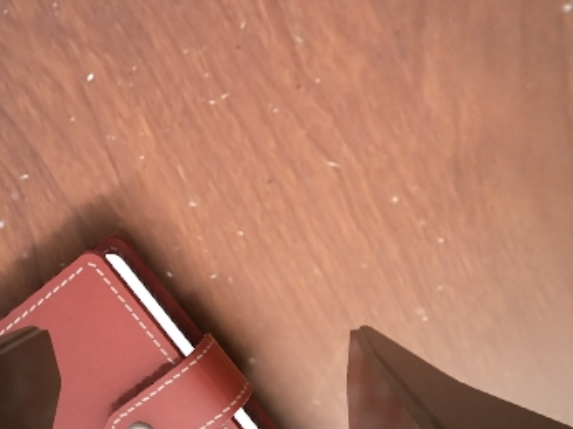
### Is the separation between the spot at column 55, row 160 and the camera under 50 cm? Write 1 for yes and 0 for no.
1

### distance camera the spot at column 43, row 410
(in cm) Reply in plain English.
Estimated at 12 cm.

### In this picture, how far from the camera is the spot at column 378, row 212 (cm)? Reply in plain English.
Estimated at 28 cm.

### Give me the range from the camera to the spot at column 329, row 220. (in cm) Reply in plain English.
Close to 28 cm.

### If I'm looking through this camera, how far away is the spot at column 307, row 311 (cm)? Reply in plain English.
About 29 cm from the camera.

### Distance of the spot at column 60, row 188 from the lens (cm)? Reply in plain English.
29 cm.

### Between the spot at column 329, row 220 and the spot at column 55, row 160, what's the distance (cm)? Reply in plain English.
That's roughly 9 cm.

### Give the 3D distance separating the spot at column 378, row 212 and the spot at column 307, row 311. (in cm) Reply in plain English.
Roughly 4 cm.

